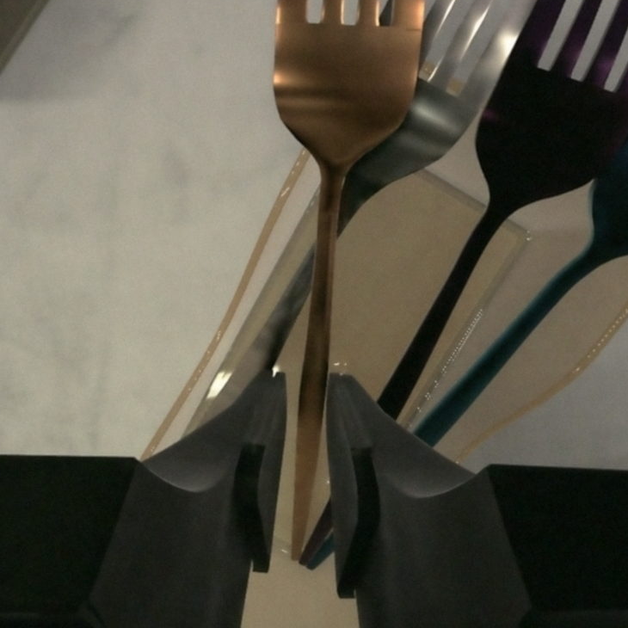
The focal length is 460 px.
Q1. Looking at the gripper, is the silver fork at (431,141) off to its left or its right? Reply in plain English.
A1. My answer: right.

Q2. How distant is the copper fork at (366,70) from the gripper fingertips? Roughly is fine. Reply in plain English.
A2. My estimate: 0.09 metres.

